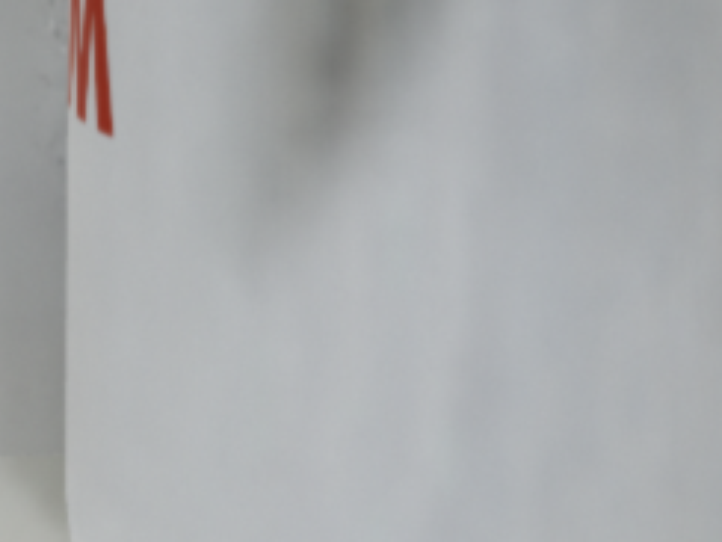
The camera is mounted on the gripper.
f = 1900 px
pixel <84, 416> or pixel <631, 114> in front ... pixel <631, 114>
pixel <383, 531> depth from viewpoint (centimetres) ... 18.5
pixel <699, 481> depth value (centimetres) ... 19.0
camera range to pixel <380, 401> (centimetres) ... 18.2
